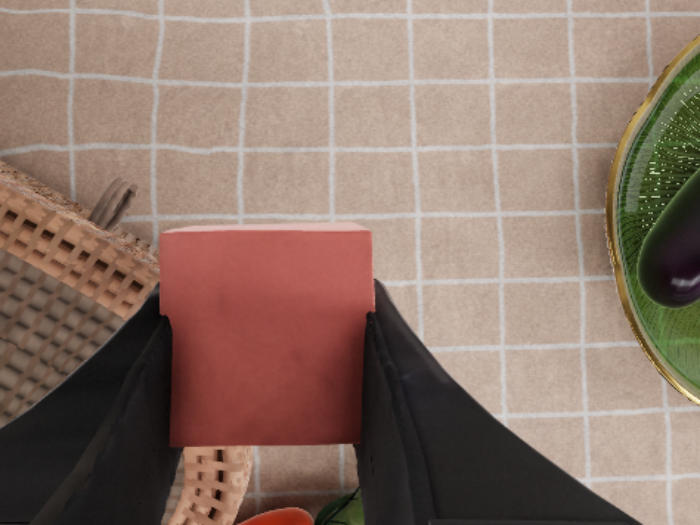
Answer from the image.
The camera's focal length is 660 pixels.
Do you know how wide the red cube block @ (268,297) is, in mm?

31 mm.

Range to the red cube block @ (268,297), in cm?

10.6 cm.

